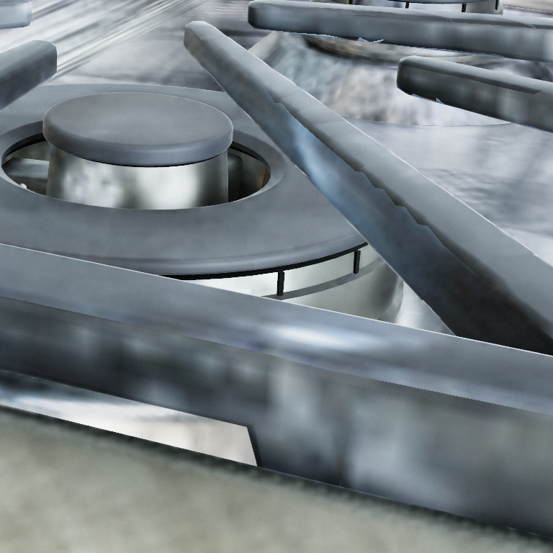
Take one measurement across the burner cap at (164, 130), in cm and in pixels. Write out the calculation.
Real size ≈ 3.9 cm
Edges: (43, 124), (232, 134)
Size in pixels = √((232 - 43)² + (134 - 124)²) = 189 px
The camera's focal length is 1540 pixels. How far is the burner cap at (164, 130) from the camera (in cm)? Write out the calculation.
Depth = focal length · real size / size in pixels = 1540 · 3.9 / 189 = 31.8 cm
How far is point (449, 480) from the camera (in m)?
0.153
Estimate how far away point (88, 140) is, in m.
0.303
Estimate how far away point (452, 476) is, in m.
0.153
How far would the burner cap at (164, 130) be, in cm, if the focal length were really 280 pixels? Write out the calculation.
Depth = focal length · real size / size in pixels = 280 · 3.9 / 189 = 5.8 cm
